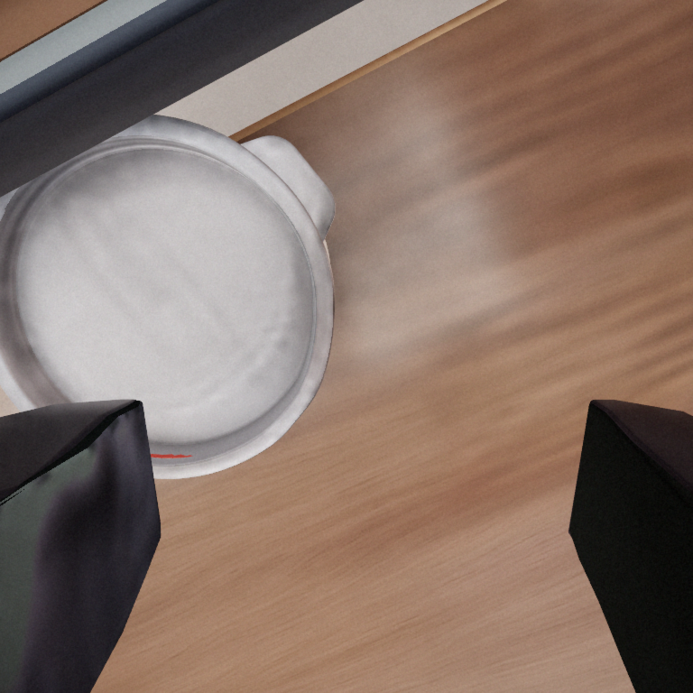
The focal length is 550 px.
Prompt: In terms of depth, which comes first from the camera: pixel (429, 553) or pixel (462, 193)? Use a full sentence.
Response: Of the two, pixel (429, 553) and pixel (462, 193), the one nearest the camera is pixel (462, 193).

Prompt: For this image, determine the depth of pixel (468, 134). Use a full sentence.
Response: Pixel (468, 134) sits 14.6 centimetres from the camera.

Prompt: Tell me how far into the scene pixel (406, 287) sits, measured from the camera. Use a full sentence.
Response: The depth of pixel (406, 287) is 15.7 centimetres.

